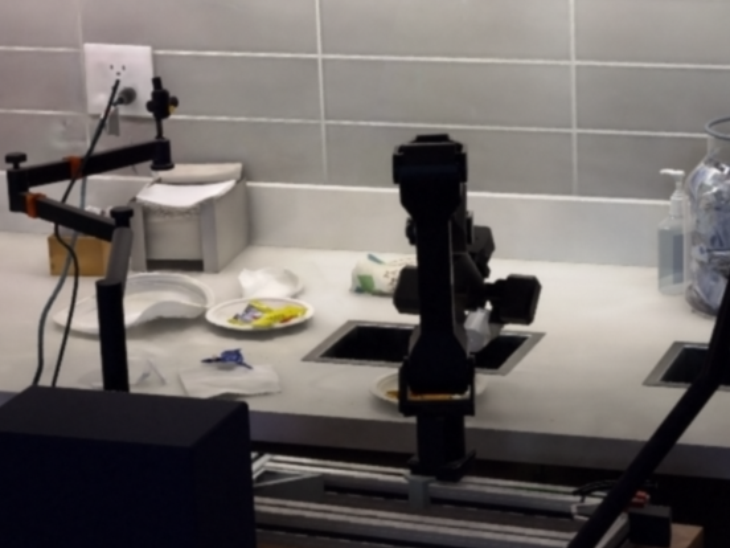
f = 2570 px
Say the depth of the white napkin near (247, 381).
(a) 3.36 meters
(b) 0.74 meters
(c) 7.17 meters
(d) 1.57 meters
(a)
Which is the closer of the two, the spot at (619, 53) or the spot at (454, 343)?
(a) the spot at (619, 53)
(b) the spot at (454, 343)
(b)
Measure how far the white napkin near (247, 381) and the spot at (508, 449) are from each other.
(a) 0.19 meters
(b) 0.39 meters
(b)
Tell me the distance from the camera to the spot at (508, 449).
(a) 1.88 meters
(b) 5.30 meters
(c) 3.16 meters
(c)
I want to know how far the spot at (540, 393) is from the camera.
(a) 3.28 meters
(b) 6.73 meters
(a)
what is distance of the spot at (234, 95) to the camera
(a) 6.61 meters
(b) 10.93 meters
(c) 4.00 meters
(c)
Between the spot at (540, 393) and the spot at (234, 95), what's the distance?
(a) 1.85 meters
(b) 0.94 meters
(b)
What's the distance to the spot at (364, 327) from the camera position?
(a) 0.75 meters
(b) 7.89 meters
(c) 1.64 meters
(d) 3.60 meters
(d)
